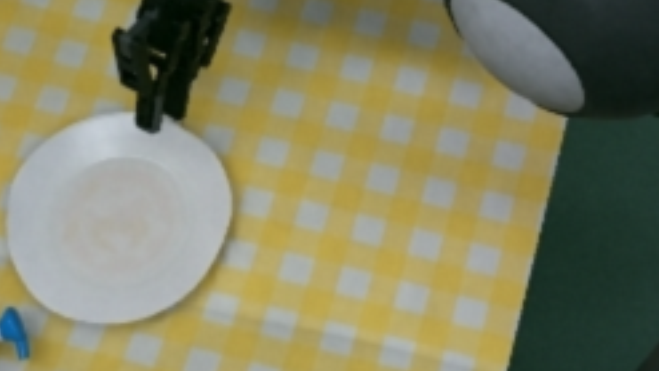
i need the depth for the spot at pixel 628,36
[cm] 39.9 centimeters
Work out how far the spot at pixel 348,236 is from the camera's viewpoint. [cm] 102.7 centimeters
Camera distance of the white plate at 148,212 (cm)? 104.7 centimeters
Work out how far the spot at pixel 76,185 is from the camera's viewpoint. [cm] 106.2 centimeters
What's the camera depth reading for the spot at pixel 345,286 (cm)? 100.9 centimeters
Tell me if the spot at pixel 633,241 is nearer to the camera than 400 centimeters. yes
